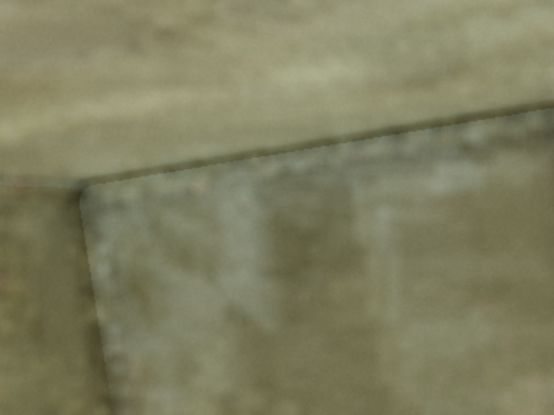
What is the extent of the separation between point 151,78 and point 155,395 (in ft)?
0.83

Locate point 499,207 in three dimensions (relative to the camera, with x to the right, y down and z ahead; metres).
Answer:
(0.083, 0.000, 0.433)

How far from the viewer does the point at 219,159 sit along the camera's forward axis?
444 millimetres

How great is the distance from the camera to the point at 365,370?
1.449 feet

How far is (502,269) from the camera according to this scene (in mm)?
433

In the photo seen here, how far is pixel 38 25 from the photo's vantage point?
0.16 metres

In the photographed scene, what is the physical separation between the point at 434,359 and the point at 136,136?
0.17 meters

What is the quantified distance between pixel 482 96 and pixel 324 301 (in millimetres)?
113

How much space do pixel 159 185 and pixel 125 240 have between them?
0.087 ft

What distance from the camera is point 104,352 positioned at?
456mm

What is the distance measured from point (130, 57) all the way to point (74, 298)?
0.848 ft

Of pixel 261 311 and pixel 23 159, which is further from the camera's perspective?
pixel 261 311

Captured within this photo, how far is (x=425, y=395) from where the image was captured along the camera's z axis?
1.436 feet

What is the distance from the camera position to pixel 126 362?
458 mm

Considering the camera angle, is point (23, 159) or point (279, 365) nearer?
point (23, 159)

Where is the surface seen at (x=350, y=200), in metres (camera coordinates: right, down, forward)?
(0.028, -0.003, 0.442)

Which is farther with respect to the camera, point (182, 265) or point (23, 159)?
point (182, 265)

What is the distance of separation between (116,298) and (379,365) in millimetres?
109

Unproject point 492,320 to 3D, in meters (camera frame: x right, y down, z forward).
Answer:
(0.081, 0.043, 0.434)

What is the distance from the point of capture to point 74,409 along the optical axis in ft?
1.39

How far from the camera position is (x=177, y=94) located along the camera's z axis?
0.833 ft
